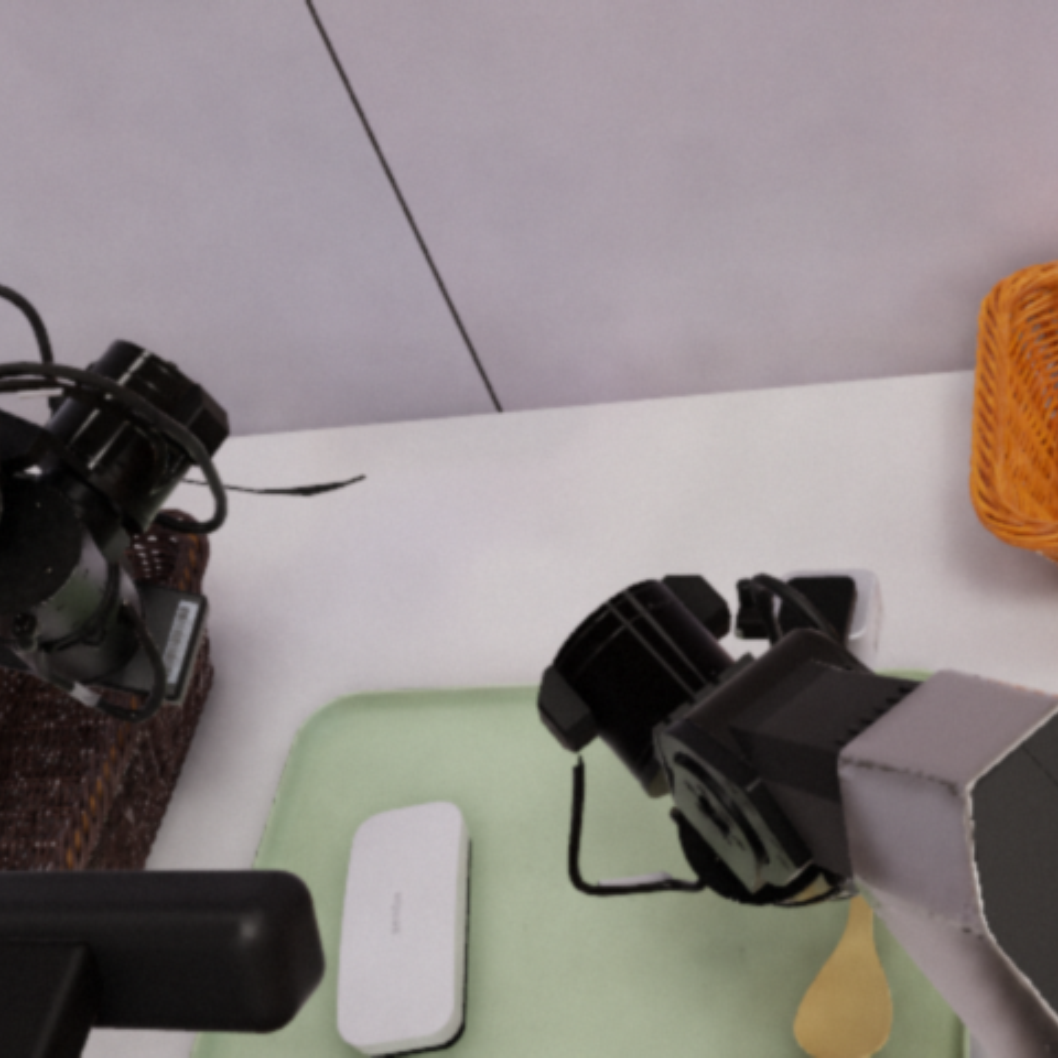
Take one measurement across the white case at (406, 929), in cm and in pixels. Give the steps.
Real span ≈ 6.3 cm
Edge pixels: (341, 927), (468, 932)
Span in the image = √((468 - 341)² + (932 - 927)²) = 127 px
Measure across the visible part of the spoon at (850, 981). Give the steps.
Real span ≈ 3.4 cm
Edge pixels: (822, 968), (890, 1001)
Span in the image = √((890 - 822)² + (1001 - 968)²) = 76 px
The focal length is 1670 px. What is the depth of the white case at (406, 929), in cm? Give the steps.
Depth = focal length · real span / span in the image = 1670 · 6.3 / 127 = 82.8 cm
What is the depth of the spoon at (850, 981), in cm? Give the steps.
Depth = focal length · real span / span in the image = 1670 · 3.4 / 76 = 74.7 cm
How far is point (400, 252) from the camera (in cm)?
101.4
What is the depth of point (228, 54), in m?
0.920
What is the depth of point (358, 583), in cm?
103.5
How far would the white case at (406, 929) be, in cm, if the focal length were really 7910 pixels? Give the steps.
Depth = focal length · real span / span in the image = 7910 · 6.3 / 127 = 392.4 cm
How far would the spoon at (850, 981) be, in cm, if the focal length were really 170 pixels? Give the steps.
Depth = focal length · real span / span in the image = 170 · 3.4 / 76 = 7.6 cm
